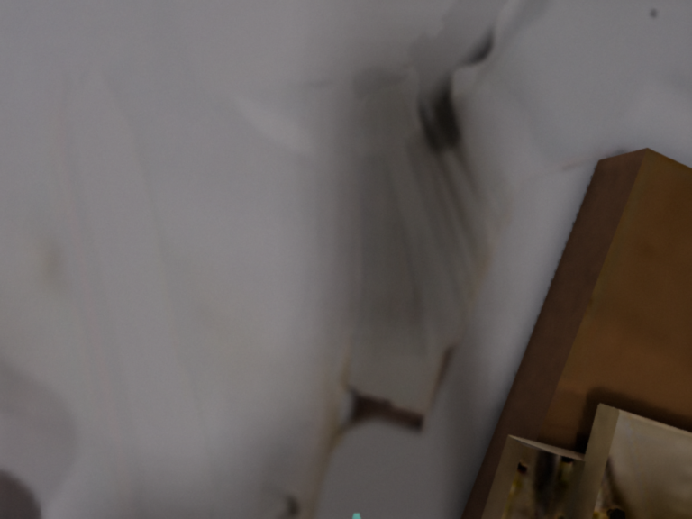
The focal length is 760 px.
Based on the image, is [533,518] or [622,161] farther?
[622,161]

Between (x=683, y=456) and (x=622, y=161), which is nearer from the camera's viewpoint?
(x=683, y=456)

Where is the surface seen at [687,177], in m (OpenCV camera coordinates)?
(0.067, -0.016, 0.149)

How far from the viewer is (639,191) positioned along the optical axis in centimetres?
14.8

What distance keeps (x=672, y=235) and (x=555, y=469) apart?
0.05 m

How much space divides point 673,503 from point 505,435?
35mm

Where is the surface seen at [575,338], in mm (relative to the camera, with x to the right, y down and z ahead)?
(44, 15, 146)

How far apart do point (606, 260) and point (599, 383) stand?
0.02m

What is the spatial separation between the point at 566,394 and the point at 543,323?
20 millimetres

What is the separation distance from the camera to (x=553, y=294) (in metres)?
0.16

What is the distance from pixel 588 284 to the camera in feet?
0.49

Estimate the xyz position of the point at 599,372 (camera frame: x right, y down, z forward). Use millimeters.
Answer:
(49, 22, 146)

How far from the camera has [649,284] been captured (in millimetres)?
148

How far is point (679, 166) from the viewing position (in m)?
0.15

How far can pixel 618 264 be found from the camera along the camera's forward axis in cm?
14.7

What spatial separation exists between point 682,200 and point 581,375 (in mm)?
40

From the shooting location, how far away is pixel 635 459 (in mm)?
130

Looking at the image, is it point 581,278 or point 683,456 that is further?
point 581,278

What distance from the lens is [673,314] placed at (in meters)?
0.15

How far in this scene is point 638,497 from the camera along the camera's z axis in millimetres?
130

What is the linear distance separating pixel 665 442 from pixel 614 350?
2.1 cm
